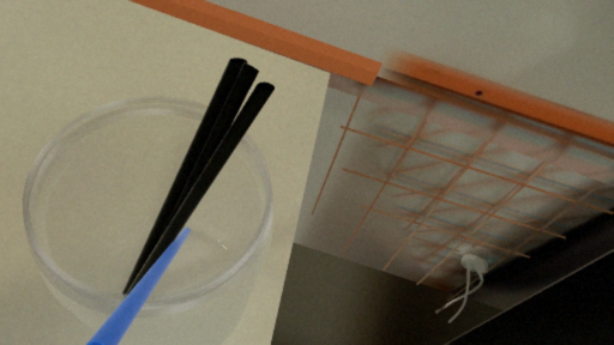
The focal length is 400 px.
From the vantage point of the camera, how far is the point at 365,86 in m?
0.562

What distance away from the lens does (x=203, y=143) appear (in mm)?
230

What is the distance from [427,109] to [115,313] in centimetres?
51.8

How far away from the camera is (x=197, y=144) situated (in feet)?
0.756

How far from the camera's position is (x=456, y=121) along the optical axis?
1.885 feet

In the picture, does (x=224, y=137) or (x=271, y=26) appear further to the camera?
(x=271, y=26)

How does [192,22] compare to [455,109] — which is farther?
[455,109]

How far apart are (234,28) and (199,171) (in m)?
0.341

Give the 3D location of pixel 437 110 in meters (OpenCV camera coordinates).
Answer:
(0.184, -0.087, 0.567)

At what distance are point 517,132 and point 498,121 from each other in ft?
0.101

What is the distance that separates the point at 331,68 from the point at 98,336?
1.575 ft

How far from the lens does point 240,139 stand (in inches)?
8.77

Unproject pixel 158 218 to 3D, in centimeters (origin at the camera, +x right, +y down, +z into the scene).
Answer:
(-10.0, 3.1, 27.1)

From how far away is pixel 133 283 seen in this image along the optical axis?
30.6 cm

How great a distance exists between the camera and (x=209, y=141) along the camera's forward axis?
0.746 feet

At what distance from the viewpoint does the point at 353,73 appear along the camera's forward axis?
538 millimetres

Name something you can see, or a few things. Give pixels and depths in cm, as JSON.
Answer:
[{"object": "black straw", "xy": [199, 144], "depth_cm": 23.0}, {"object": "blue straw", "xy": [157, 270], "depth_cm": 18.9}]

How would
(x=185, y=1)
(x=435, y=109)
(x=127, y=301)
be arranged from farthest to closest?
(x=435, y=109) → (x=185, y=1) → (x=127, y=301)
